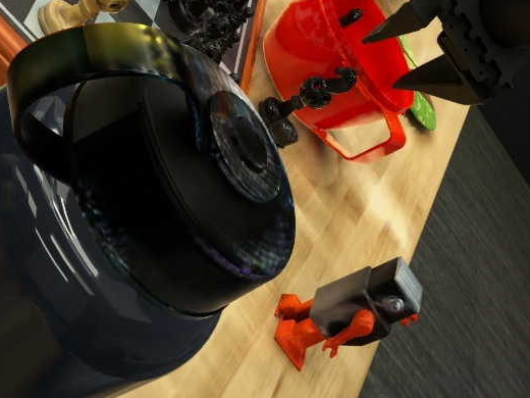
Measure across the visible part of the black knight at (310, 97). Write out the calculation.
Actual span ≈ 2.4 cm
Edge pixels: (303, 81), (316, 108)
Span in pixels = √((316 - 303)² + (108 - 81)²) = 30 px
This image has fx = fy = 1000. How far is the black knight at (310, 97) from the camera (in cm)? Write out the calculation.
Distance from the camera = focal length · actual span / span in pixels = 1000 · 2.4 / 30 = 80.0 cm
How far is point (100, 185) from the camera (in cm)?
23.1
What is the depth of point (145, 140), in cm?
22.7
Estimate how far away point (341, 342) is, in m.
0.643
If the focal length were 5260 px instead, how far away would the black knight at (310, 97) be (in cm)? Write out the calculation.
Distance from the camera = focal length · actual span / span in pixels = 5260 · 2.4 / 30 = 420.8 cm
